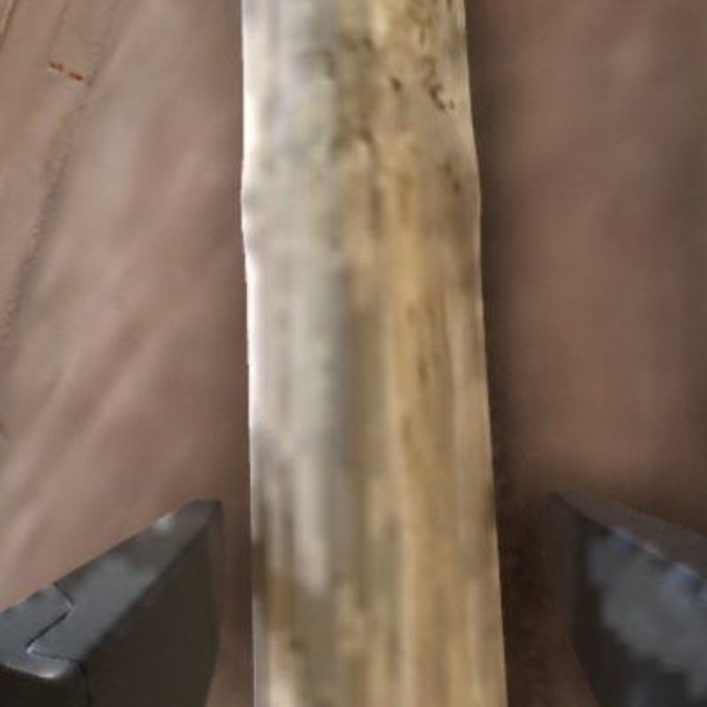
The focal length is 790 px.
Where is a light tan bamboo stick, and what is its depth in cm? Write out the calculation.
Pixel: (333, 111)
Opposite edges: (250, 436), (490, 430)
Size in the image = sqrt((490 - 250)^2 + (436 - 430)^2) = 240 px
Real size ≈ 3.2 cm
Distance from the camera = focal length * real size / size in the image = 790 * 3.2 / 240 = 10.5 cm
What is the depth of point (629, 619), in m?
0.087
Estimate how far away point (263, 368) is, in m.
0.106
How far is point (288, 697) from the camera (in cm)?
9.7
